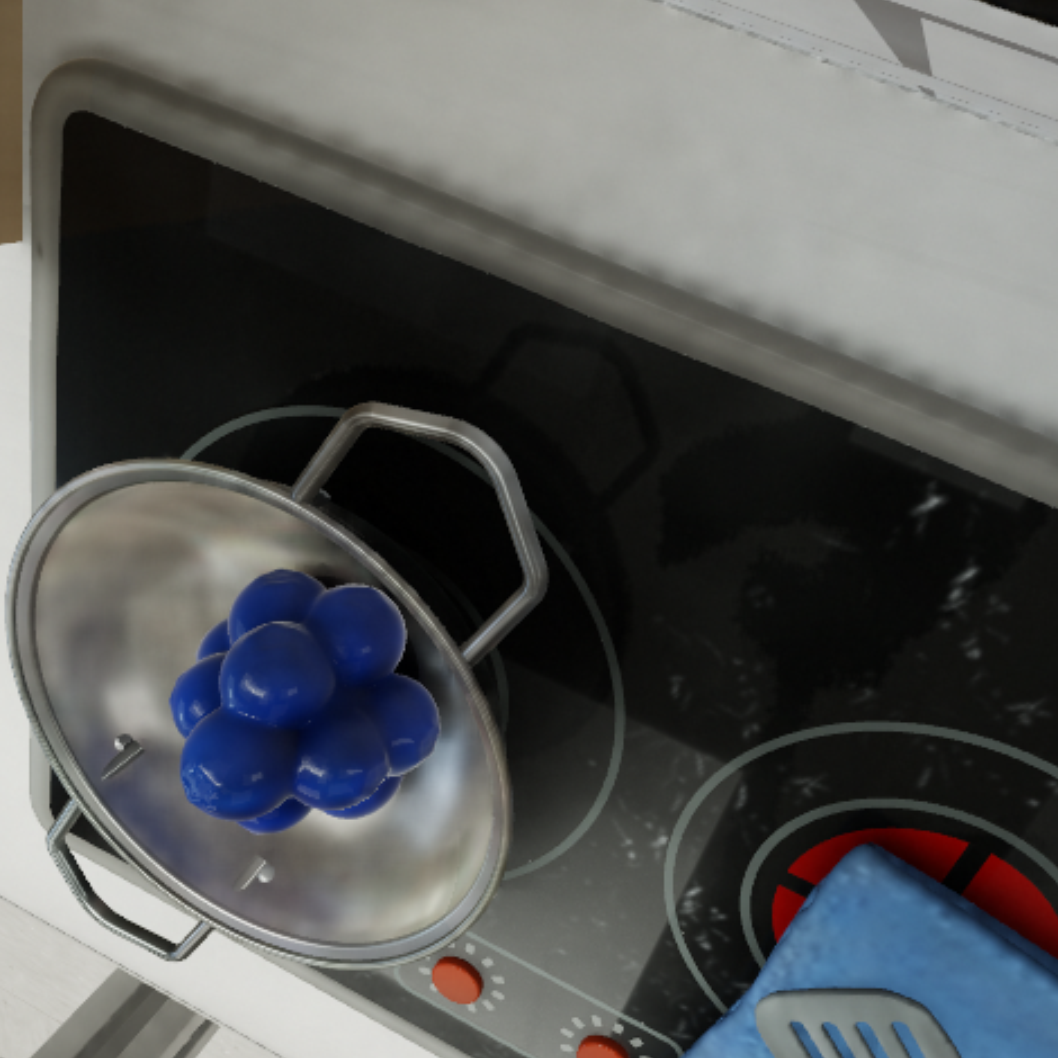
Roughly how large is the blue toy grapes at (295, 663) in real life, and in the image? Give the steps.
Actual span ≈ 4.2 cm
Edge pixels: (279, 569), (320, 809)
Span in the image = sqrt((320 - 279)^2 + (809 - 569)^2) = 243 px
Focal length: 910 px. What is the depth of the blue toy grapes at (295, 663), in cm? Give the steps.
Depth = focal length * actual span / span in the image = 910 * 4.2 / 243 = 15.7 cm
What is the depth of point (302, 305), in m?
0.153
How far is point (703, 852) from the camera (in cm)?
17.0
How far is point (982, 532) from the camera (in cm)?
13.2
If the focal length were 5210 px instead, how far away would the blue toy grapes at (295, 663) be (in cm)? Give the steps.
Depth = focal length * actual span / span in the image = 5210 * 4.2 / 243 = 90.0 cm
